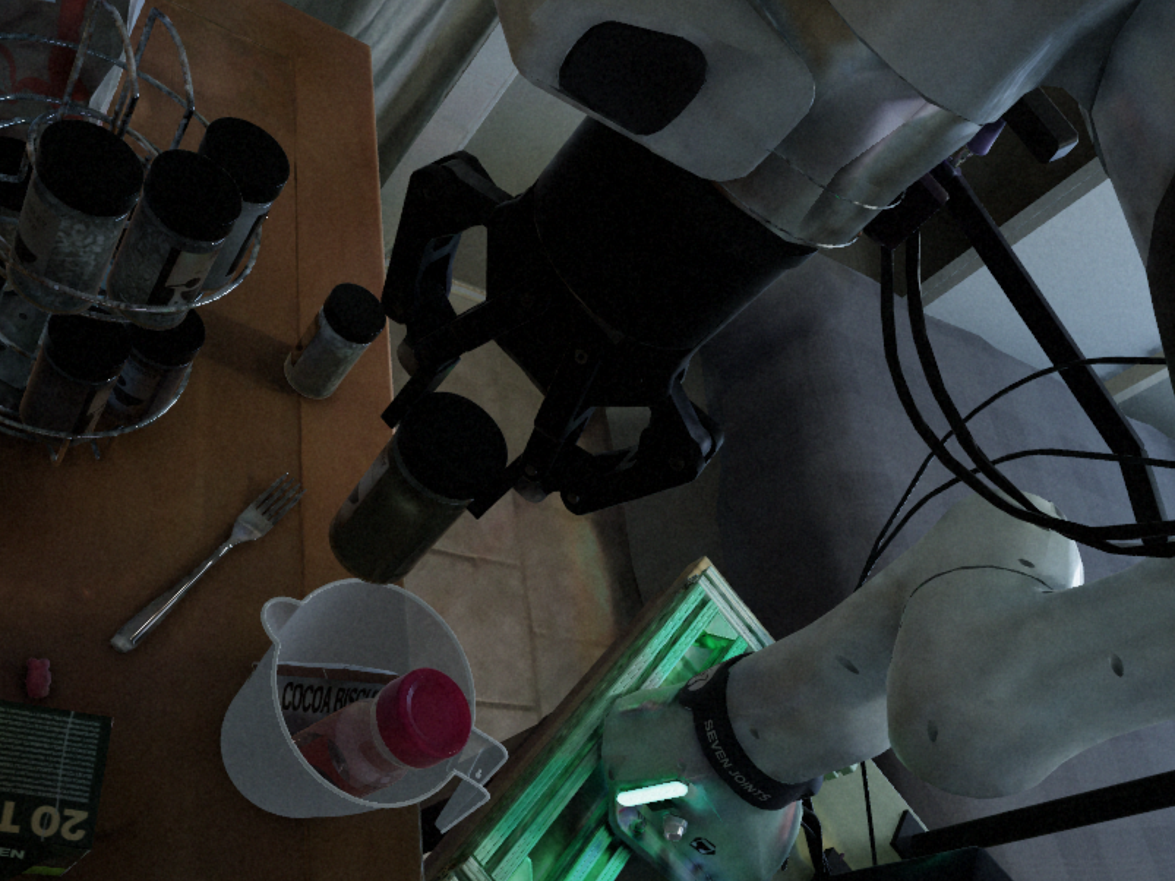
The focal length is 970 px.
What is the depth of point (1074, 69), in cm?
23.5
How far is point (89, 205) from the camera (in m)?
0.438
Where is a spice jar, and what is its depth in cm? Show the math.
Position in the image: (457, 444)
Edge pixels: (377, 455), (453, 525)
Size in pixels = √((453 - 377)² + (525 - 455)²) = 103 px
Actual size ≈ 4.3 cm
Distance from the camera = focal length · actual size / size in pixels = 970 · 4.3 / 103 = 40.5 cm
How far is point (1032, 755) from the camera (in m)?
0.562
